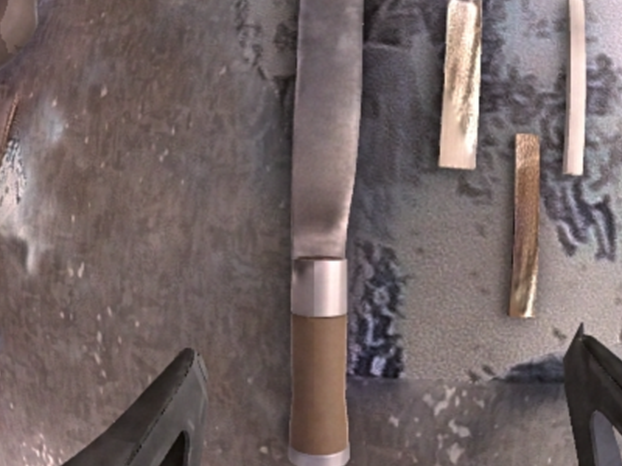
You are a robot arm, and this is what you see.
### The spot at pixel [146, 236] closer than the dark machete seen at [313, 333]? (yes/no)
no

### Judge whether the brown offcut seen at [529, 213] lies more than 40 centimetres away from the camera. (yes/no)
no

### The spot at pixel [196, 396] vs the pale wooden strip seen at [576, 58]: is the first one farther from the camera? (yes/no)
no

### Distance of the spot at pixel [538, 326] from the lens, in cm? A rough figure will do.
26

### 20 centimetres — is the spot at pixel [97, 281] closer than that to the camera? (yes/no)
no

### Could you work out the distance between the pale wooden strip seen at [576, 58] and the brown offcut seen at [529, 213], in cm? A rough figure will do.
11

